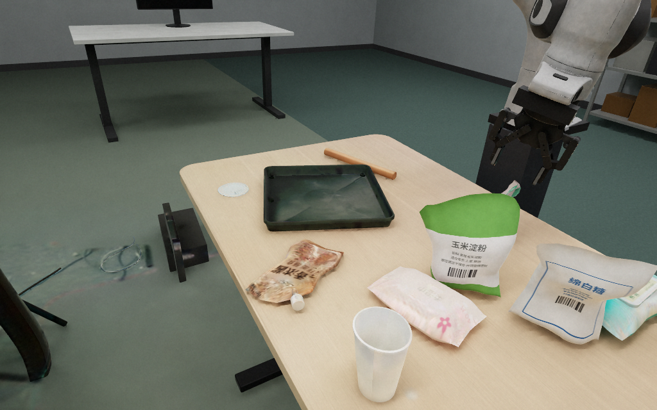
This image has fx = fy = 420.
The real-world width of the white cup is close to 0.067 m.
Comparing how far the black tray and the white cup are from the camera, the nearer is the white cup.
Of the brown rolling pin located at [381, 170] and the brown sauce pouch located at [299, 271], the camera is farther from the brown rolling pin.
